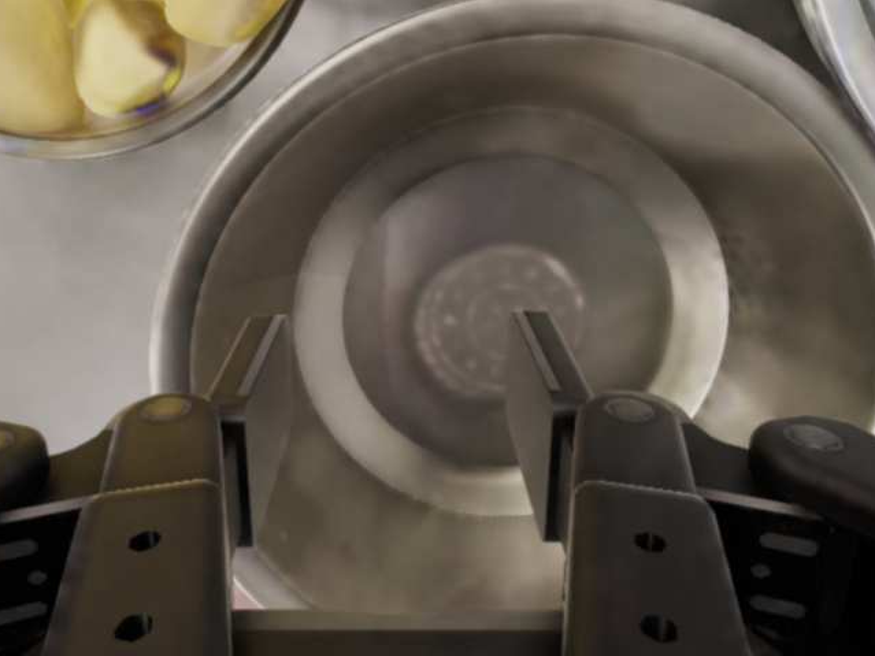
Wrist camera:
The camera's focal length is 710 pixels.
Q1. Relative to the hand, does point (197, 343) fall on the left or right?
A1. left

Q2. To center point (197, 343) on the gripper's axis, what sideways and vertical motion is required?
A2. left by 6.3cm / down by 3.2cm

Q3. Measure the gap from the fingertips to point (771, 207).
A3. about 16.3cm

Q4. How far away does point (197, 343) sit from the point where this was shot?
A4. about 22.1cm

